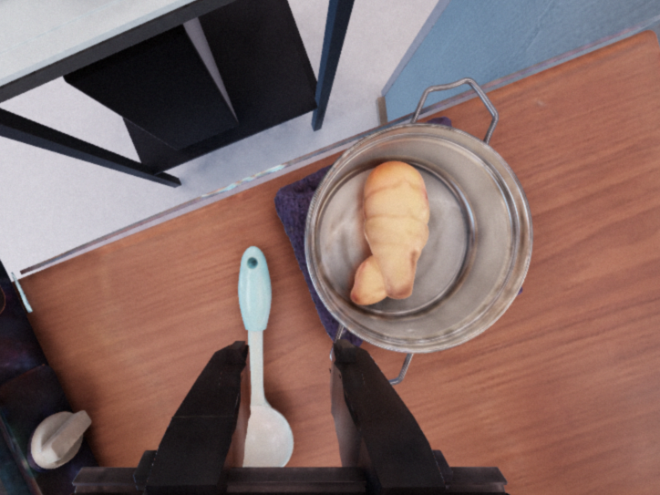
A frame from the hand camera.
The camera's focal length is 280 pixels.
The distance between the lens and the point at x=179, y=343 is 16.2 cm.
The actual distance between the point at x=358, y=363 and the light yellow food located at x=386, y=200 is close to 7.7 cm.
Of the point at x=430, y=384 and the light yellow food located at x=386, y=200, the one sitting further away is the point at x=430, y=384.
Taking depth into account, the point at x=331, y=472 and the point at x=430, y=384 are 13.6 cm apart.
